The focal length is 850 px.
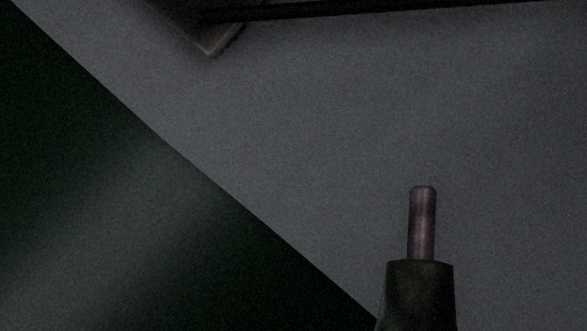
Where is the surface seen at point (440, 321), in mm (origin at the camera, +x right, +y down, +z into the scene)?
(17, 17, 95)

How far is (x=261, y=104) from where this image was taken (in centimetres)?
15.7

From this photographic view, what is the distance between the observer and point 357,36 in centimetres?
15.5

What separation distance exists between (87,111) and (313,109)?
42 millimetres

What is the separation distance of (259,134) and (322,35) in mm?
21

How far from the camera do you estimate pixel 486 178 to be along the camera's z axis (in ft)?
0.514

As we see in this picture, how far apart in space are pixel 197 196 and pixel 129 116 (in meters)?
0.019

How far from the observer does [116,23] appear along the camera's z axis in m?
0.156

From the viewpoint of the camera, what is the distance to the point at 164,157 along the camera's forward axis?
16.0 cm

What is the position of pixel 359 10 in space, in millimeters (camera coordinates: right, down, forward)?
(11, -26, 143)

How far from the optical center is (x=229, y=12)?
0.475ft

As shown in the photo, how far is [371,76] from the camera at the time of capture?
15.6 cm

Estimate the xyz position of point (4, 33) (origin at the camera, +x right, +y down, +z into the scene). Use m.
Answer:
(-0.053, -0.024, 0.159)

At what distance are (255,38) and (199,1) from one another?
0.045 feet

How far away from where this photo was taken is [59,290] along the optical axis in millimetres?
163

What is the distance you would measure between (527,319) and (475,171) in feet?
0.098

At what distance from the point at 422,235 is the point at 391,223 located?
0.197 ft

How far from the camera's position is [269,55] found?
15.6 centimetres
